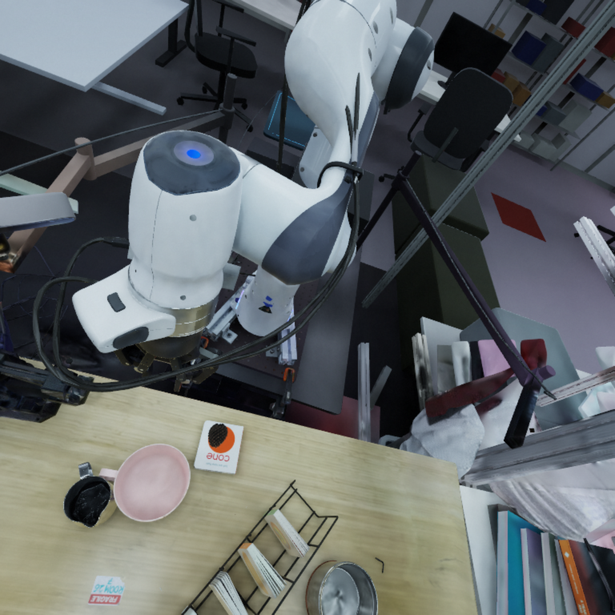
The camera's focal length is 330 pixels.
Operator: How far back from the lens is the book located at (508, 522) in mm? Just the number.
Robot: 859
Operator: Which is farther away in this picture, the pink mug located at (155, 472) or the spot at pixel (48, 211)?
Robot: pink mug located at (155, 472)
Operator: How far is the spot at pixel (38, 476) from where the picture was taken in mm? Just the number.
Robot: 615
Operator: Which sits in front relative to the camera, the spot at pixel (155, 237) or the spot at pixel (295, 525)?
Robot: spot at pixel (155, 237)
Operator: What is the depth value of the spot at pixel (286, 496) in mm? Just the number.
Robot: 738
Operator: Depth of the spot at pixel (386, 21) from the viewer in mm? Just the number.
Robot: 414
